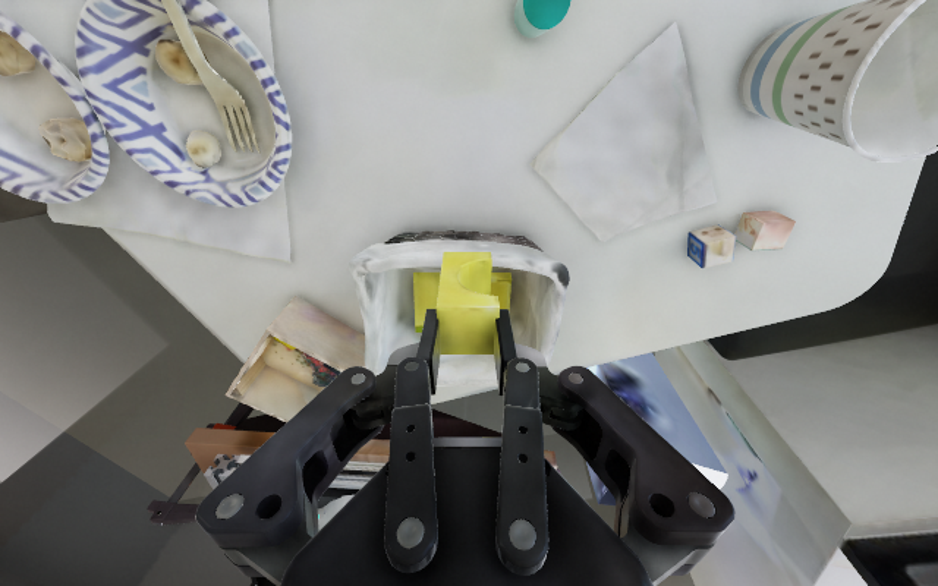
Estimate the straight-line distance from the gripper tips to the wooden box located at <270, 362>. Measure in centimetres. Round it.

39

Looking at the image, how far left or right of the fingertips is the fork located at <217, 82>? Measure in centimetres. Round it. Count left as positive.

19

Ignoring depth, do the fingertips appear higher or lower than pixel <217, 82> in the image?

lower

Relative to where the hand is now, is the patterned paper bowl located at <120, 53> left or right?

left

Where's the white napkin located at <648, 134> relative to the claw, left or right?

right

